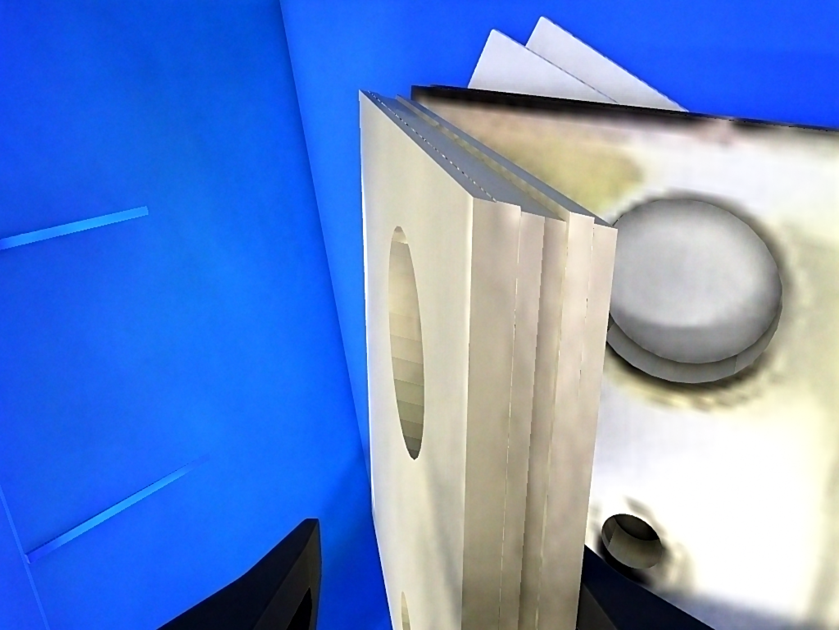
the white rectangular sheet near (562, 41) gripper-relative location: 4 cm to the right, 10 cm up, 12 cm forward
